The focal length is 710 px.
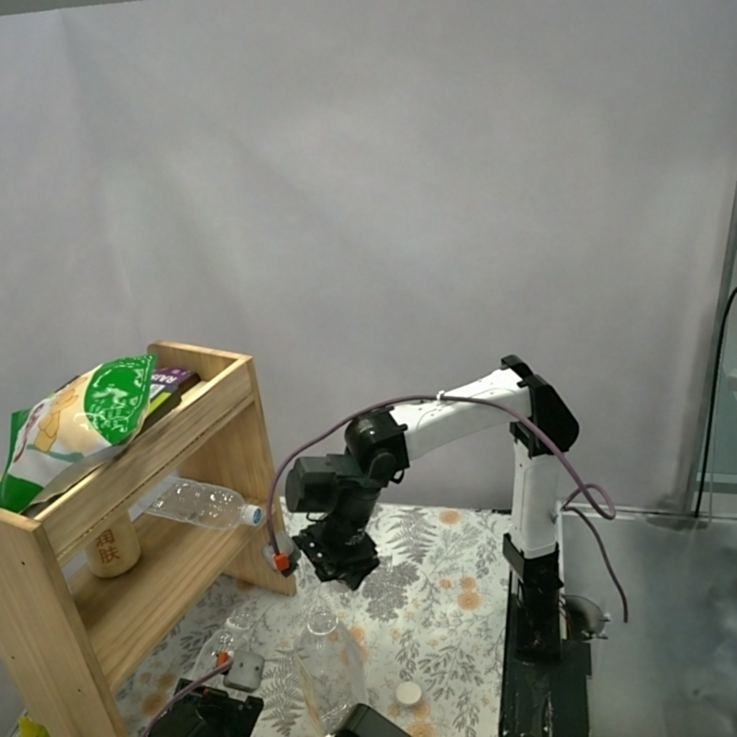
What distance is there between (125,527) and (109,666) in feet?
0.639

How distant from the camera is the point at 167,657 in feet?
3.845

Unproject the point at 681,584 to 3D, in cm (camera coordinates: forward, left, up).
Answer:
(121.8, -53.8, -37.1)

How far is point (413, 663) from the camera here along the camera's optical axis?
1120mm

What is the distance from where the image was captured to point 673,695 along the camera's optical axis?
3.414 ft

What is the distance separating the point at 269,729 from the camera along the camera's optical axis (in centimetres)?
104.3

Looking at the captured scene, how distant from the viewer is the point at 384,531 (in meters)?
1.391

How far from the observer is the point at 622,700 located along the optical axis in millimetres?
1041

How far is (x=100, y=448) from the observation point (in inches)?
31.52

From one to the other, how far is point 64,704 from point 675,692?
86.1 centimetres

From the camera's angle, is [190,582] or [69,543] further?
[190,582]

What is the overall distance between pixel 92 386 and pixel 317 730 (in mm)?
565

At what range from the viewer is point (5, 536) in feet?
2.522

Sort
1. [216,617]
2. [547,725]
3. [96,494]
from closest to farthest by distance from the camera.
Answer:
[96,494]
[547,725]
[216,617]

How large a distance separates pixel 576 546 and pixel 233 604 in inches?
25.03

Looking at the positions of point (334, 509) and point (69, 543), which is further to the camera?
point (334, 509)

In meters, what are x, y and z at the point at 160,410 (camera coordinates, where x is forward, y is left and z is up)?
(0.993, 0.292, -0.059)
